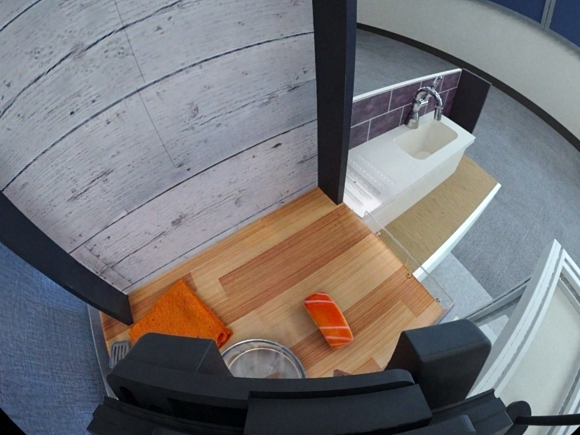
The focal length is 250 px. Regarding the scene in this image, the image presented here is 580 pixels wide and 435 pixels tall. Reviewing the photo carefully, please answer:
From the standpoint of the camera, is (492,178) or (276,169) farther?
(492,178)

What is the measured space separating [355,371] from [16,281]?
442 millimetres

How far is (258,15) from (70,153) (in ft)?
0.629

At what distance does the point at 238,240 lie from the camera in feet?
1.107

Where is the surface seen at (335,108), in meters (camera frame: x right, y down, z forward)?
(0.046, -0.113, 0.243)

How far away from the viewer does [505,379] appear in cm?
18.5

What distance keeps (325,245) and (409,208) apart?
0.268 metres

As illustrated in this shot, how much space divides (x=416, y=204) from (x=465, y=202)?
0.137 metres

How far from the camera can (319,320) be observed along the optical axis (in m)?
0.243

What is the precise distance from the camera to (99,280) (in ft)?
0.797

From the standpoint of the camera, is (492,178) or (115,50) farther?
(492,178)

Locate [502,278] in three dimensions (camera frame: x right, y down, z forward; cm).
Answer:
(88.9, 25.5, 77.3)

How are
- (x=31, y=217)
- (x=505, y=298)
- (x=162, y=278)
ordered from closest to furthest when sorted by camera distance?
(x=31, y=217), (x=162, y=278), (x=505, y=298)

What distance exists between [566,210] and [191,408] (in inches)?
77.25

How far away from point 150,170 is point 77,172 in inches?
2.80

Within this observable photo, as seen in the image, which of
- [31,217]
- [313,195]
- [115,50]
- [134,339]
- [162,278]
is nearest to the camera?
[115,50]

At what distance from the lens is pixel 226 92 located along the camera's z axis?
201mm

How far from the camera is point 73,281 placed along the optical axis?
0.186 metres

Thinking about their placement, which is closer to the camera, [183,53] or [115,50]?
[115,50]

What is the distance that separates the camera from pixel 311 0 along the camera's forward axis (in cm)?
17.0

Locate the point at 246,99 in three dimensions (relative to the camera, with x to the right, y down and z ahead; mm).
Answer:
(-41, -111, 217)

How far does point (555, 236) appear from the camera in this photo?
2.711 ft

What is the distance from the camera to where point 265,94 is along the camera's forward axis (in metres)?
0.224
